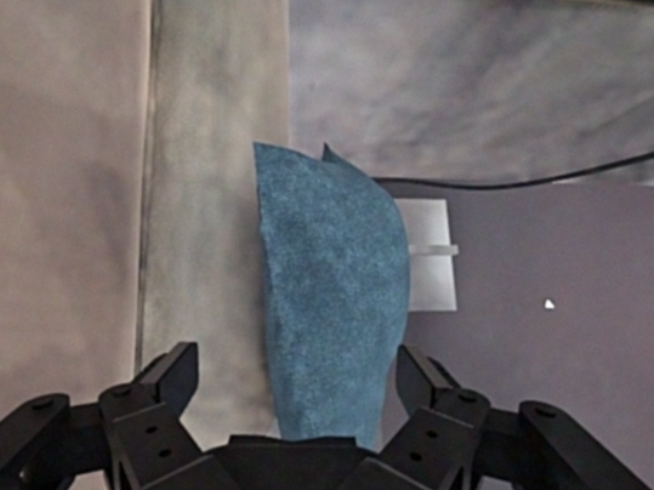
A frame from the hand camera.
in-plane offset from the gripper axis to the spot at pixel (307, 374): Right: 0.5 centimetres, down: 5.4 centimetres.
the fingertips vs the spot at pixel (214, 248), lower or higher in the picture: Lower.
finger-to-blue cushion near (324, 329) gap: 9.0 centimetres.
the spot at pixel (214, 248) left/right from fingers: Left: 8.3 centimetres.
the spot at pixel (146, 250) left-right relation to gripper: Left.
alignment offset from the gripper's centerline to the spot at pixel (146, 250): Left: 14.1 centimetres, up: 3.1 centimetres.
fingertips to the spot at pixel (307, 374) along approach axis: 8.9 centimetres.
